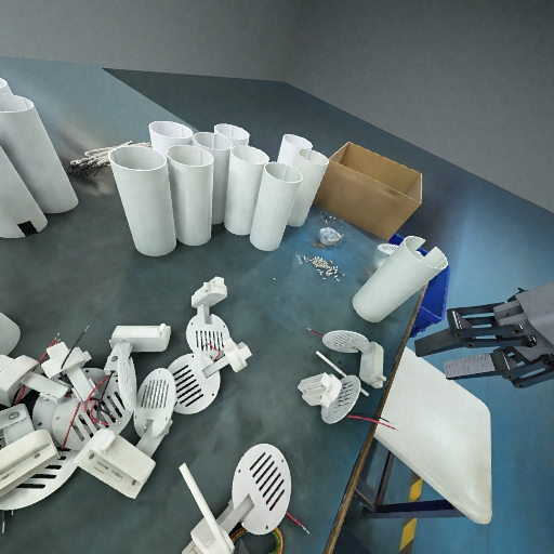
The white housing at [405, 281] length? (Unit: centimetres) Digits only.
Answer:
18.0
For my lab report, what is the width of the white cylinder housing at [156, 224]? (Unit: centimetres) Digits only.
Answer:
8.5
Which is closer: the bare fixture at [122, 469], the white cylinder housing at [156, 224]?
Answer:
bare fixture
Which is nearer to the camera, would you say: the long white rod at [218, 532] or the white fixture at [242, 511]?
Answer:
long white rod
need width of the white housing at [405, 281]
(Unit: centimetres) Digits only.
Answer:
8.3
